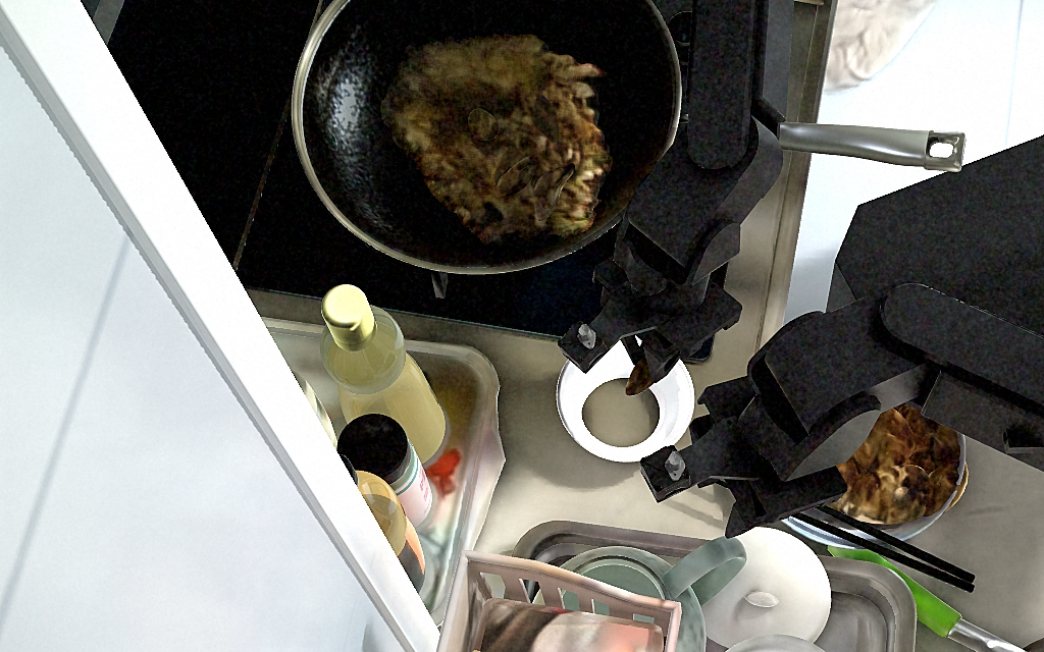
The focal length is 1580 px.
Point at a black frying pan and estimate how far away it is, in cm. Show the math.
Pixel: (336, 116)
Opposite edges: (293, 137), (674, 137)
Apparent size = 674 - 293 = 381 px
True size ≈ 31.7 cm
Depth = focal length * true size / apparent size = 1580 * 31.7 / 381 = 131.5 cm
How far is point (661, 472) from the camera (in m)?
1.013
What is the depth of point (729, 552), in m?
1.165
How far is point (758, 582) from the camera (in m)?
1.230
